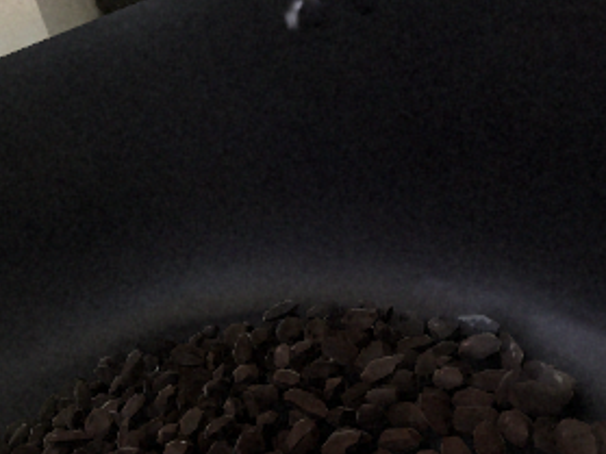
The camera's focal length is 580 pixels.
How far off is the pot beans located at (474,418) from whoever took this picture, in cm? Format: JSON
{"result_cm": 13.1}
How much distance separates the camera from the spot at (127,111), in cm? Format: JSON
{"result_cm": 18.8}
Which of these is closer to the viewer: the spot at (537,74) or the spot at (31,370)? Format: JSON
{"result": "spot at (537,74)"}
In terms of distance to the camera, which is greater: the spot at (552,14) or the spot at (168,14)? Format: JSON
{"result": "spot at (168,14)"}
